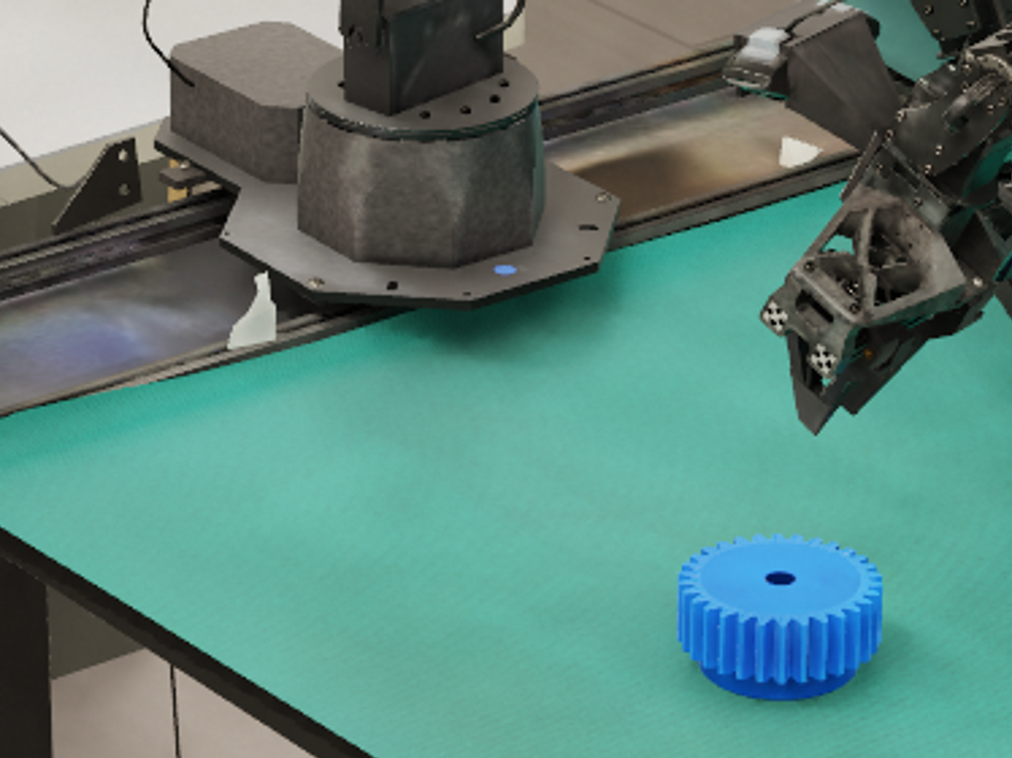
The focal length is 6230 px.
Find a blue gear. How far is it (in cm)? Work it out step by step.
Position in the image: (734, 610)
Edges: (677, 617), (882, 617)
Apparent size = 882 - 677 = 205 px
Physical size ≈ 9.7 cm
Distance = focal length × physical size / apparent size = 6230 × 9.7 / 205 = 294.8 cm
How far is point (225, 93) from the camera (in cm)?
339.3
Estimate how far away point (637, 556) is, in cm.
308.9
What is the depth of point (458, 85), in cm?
331.3
